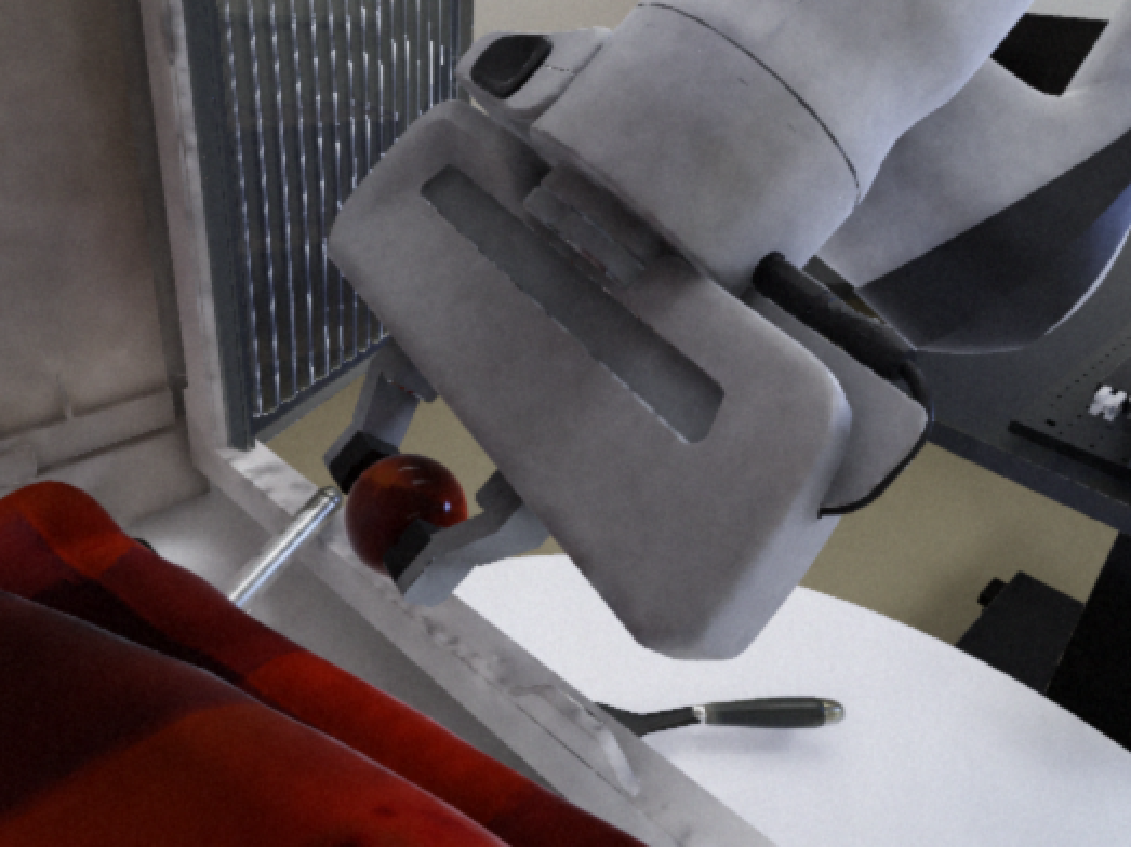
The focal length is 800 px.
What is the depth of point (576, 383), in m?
0.21
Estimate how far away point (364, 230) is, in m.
0.28
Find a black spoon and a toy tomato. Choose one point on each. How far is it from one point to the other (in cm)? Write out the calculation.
Black spoon: at (796, 709), depth ≈ 57.7 cm
Toy tomato: at (375, 526), depth ≈ 23.2 cm
Difference in the image plane ≈ 30.5 cm
Depth difference = 57.7 - 23.2 = 34.5 cm
Straight-line distance = √(difference in the image plane² + depth difference²) = √(30.5² + 34.5²) = 46.0 cm
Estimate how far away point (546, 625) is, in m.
0.68
